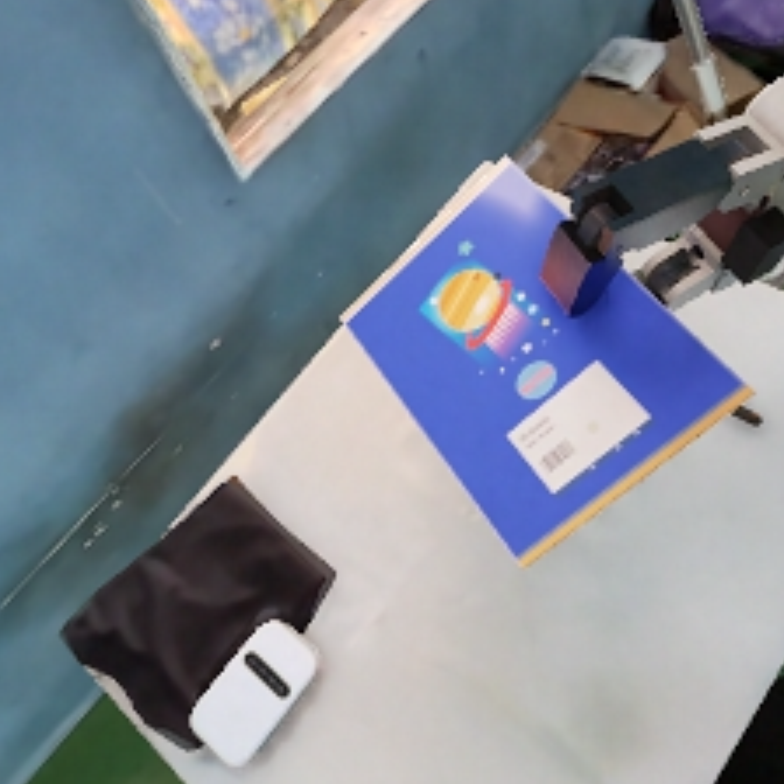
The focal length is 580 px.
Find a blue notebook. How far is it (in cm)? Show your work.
Location: (456, 327)
Opposite edges: (423, 433), (630, 276)
Apparent size = √((630 - 423)² + (433 - 276)²) = 260 px
Real size ≈ 16.2 cm
Distance = focal length · real size / apparent size = 580 · 16.2 / 260 = 36.1 cm
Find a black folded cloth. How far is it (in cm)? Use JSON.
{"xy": [183, 617], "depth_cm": 51.7}
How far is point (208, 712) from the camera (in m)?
0.473
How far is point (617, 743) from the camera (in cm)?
43.0
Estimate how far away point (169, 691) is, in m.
0.497
